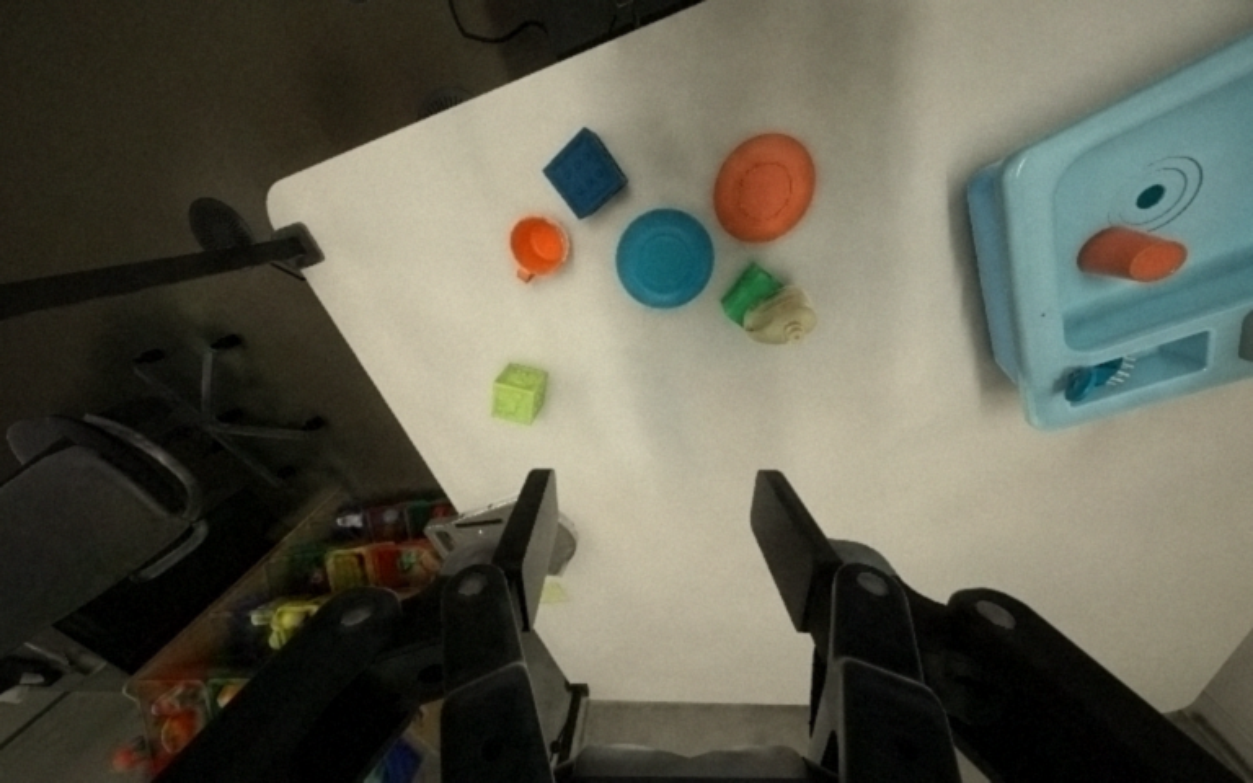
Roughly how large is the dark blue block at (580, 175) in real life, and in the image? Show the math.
Physical size ≈ 6.2 cm
Edges: (558, 193), (610, 153)
Size in the image = sqrt((610 - 558)^2 + (193 - 153)^2) = 66 px
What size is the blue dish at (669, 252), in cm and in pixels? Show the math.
Physical size ≈ 9.6 cm
Edges: (664, 208), (664, 308)
Size in the image = 308 - 208 = 100 px
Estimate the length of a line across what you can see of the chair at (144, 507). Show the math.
Physical size ≈ 50.2 cm
Edges: (95, 414), (175, 564)
Size in the image = sqrt((175 - 95)^2 + (564 - 414)^2) = 170 px
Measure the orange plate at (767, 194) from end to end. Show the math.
Physical size ≈ 9.4 cm
Edges: (730, 154), (797, 221)
Size in the image = sqrt((797 - 730)^2 + (221 - 154)^2) = 95 px
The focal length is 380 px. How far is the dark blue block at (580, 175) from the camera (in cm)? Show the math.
Distance = focal length * physical size / size in the image = 380 * 6.2 / 66 = 35.7 cm
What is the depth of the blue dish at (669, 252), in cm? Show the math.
Distance = focal length * physical size / size in the image = 380 * 9.6 / 100 = 36.5 cm
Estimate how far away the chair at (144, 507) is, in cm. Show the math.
Distance = focal length * physical size / size in the image = 380 * 50.2 / 170 = 112.2 cm
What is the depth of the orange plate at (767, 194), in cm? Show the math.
Distance = focal length * physical size / size in the image = 380 * 9.4 / 95 = 37.6 cm
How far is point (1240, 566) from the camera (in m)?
0.527
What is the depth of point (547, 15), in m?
0.683
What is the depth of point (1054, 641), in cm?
6.1
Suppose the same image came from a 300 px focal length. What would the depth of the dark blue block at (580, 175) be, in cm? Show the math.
Distance = focal length * physical size / size in the image = 300 * 6.2 / 66 = 28.2 cm
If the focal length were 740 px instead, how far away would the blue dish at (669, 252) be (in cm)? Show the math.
Distance = focal length * physical size / size in the image = 740 * 9.6 / 100 = 71.0 cm
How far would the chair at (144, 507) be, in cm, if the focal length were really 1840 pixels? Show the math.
Distance = focal length * physical size / size in the image = 1840 * 50.2 / 170 = 543.3 cm
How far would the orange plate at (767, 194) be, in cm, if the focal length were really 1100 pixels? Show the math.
Distance = focal length * physical size / size in the image = 1100 * 9.4 / 95 = 108.8 cm
